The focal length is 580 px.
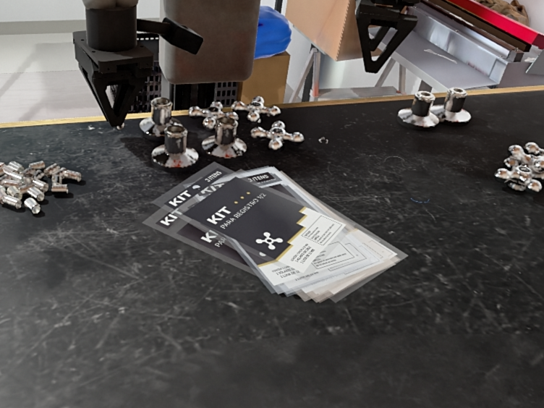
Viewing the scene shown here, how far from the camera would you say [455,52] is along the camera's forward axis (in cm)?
160.6

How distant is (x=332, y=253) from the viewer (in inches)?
22.43

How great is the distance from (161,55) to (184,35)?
0.40 metres

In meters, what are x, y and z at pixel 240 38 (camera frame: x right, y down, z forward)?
(-0.057, -0.295, 1.037)

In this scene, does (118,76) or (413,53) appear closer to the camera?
(118,76)

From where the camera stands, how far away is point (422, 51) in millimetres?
1639

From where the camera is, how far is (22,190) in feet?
1.93

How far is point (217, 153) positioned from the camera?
2.296 ft

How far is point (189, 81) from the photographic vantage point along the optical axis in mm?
1053

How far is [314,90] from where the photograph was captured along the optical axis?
2.12 meters

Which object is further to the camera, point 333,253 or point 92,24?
point 92,24

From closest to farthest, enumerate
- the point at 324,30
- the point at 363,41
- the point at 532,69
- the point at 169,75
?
the point at 363,41 → the point at 169,75 → the point at 532,69 → the point at 324,30

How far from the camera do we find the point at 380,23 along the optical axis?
0.68m

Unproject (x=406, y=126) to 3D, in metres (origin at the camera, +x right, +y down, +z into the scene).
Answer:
(0.187, -0.109, 0.839)

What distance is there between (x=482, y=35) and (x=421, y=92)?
31.88 inches

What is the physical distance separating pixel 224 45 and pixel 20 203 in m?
0.56

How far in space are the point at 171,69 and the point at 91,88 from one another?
0.37 metres

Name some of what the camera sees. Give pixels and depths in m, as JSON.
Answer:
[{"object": "chrome cross handle", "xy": [275, 144], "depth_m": 0.710}, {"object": "round chrome fitting", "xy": [163, 115], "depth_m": 0.723}, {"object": "plastic packet", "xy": [229, 194], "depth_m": 0.625}]
